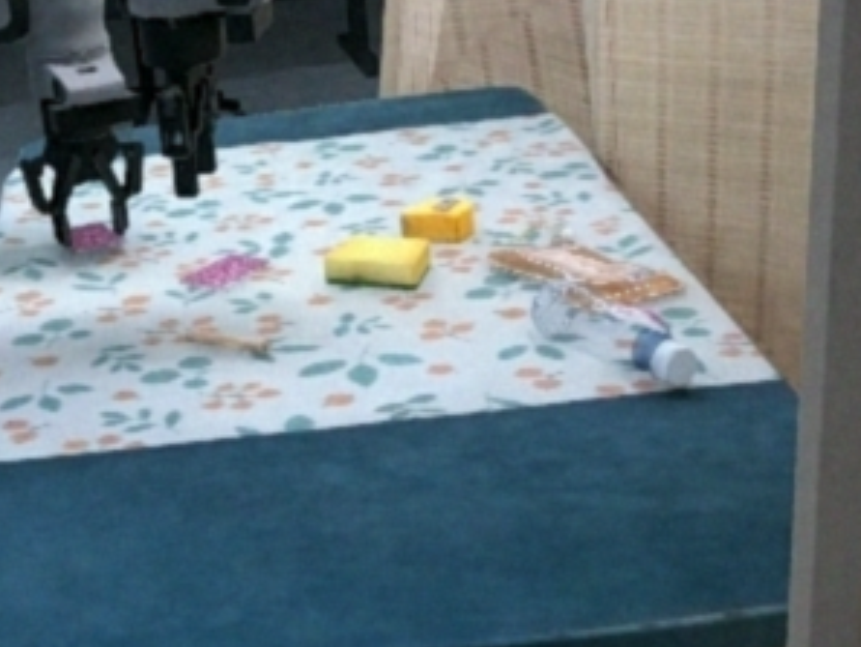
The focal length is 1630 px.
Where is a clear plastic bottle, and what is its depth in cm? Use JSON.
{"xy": [618, 340], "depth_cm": 132.9}
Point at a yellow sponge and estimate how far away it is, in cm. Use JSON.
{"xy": [369, 271], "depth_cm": 159.9}
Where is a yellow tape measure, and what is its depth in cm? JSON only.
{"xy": [444, 219], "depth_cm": 169.0}
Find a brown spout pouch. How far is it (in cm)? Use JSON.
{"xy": [616, 274], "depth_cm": 152.1}
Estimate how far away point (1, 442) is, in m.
1.353
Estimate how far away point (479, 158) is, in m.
1.978
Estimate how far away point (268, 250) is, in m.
1.742
